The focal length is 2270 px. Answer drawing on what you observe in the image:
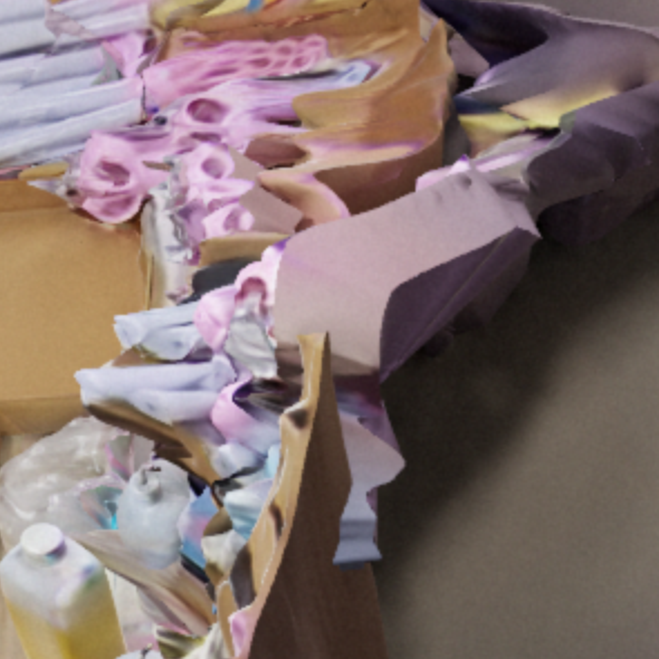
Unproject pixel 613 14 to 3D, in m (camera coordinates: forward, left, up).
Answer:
(2.938, -0.364, 0.404)

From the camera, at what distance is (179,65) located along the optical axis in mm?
2829

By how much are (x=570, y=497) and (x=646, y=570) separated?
122 millimetres

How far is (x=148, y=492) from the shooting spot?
222.7 cm

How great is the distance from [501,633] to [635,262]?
540mm

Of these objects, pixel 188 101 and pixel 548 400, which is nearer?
pixel 548 400

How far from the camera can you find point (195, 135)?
8.891 feet

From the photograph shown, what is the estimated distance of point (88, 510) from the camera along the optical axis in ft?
7.810

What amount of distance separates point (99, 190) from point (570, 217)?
1.800 feet

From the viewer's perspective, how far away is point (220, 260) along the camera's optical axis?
2354mm

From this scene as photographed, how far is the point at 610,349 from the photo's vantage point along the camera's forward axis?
2545 millimetres

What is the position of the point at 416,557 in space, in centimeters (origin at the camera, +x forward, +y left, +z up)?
(237.0, -9.0, -23.7)

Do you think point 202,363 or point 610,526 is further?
point 610,526

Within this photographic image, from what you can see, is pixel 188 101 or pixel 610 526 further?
pixel 188 101

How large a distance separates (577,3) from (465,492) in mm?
820

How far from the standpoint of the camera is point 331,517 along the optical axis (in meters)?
2.039

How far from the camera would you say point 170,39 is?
2911 millimetres
